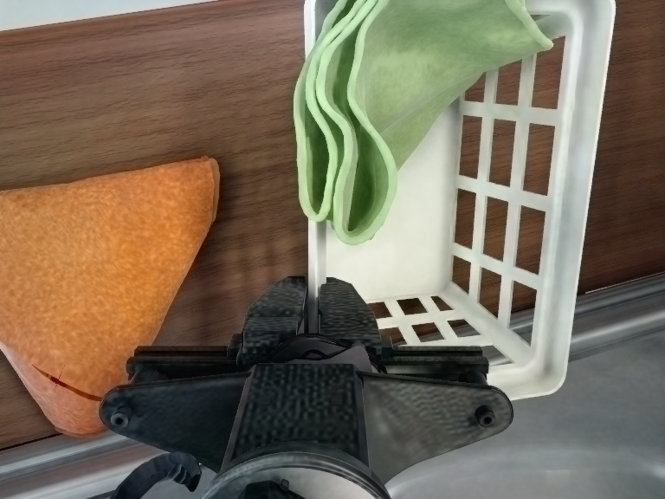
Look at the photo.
Is the spot at x=146, y=329 or is the green rag at x=391, y=84 the farther one from the camera? Answer in a sentence.
Comparing the green rag at x=391, y=84 and the spot at x=146, y=329, the more distant object is the spot at x=146, y=329.
If you measured straight from the green rag at x=391, y=84 to the white basket at x=382, y=262 with a ruler, what would you get? In mm, please. Answer in a sentence.
The estimated distance from the white basket at x=382, y=262 to the green rag at x=391, y=84 is 96 millimetres.
which of the spot at x=380, y=456 and the spot at x=69, y=29 does the camera see from farther away
Answer in a sentence.
Of the spot at x=380, y=456 and the spot at x=69, y=29, the more distant from the viewpoint is the spot at x=69, y=29.
